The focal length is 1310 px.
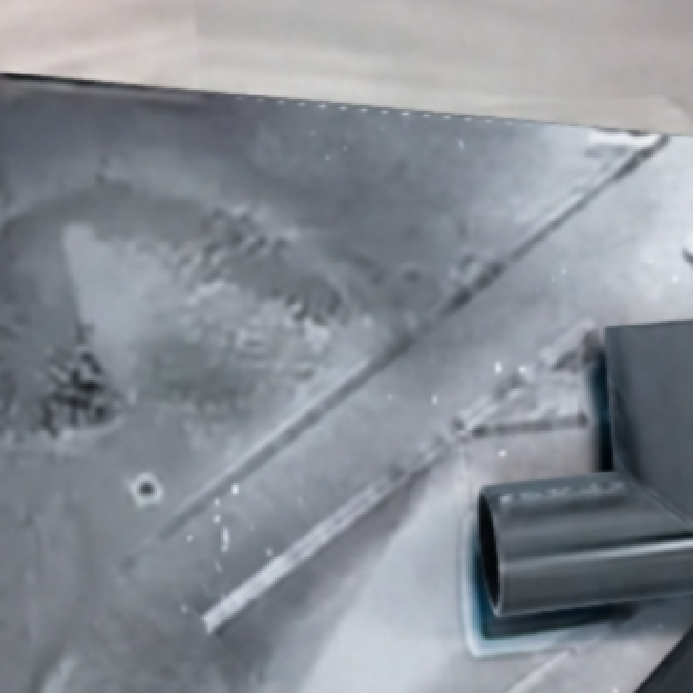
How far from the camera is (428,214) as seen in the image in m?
0.290

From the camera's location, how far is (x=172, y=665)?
0.938ft

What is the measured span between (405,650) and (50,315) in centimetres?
10.7

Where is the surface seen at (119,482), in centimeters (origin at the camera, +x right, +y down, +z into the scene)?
(-4.9, 3.0, 28.6)

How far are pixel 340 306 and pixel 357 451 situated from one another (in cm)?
3.2

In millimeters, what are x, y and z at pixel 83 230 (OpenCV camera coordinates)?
(-57, -25, 286)

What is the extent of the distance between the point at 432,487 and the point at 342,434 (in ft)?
0.076

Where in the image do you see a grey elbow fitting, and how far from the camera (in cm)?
(535,552), 26.2 cm

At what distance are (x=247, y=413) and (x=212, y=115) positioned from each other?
6.5 cm

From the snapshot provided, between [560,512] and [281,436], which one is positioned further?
[281,436]

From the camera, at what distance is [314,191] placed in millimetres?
288

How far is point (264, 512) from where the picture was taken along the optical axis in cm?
28.7

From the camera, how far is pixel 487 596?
11.40 inches

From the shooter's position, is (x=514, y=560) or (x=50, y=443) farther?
(x=50, y=443)

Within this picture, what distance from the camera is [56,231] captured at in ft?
0.937

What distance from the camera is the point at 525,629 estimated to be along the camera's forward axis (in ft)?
0.951

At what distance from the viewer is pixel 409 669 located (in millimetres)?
288
